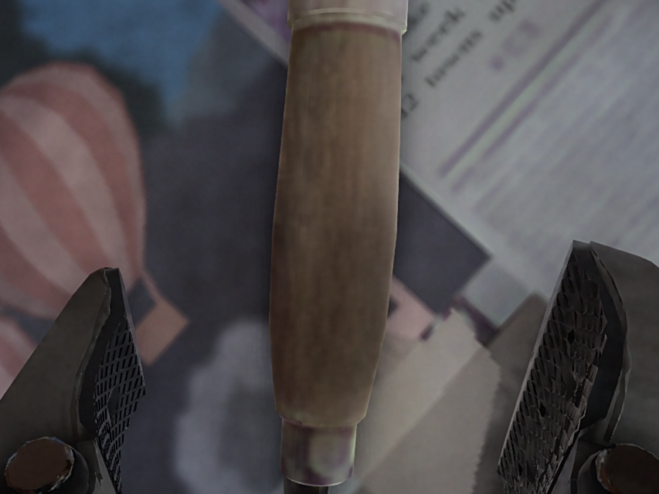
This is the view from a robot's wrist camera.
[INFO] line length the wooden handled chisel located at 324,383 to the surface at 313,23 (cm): 7.0
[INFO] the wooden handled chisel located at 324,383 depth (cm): 13.4
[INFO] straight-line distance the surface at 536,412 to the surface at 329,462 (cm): 4.5
